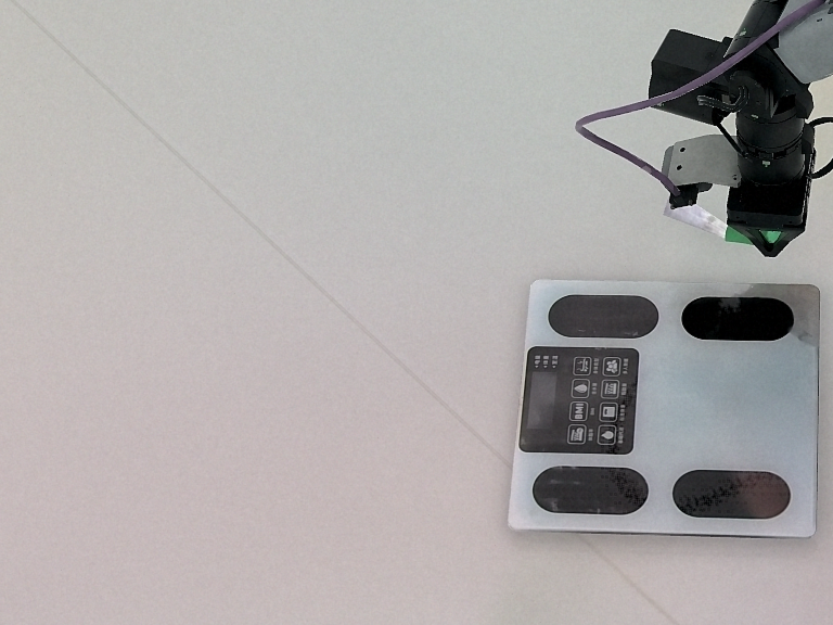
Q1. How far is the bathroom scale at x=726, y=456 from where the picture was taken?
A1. 2.09 metres

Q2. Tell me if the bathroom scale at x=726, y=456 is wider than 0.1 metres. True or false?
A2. true

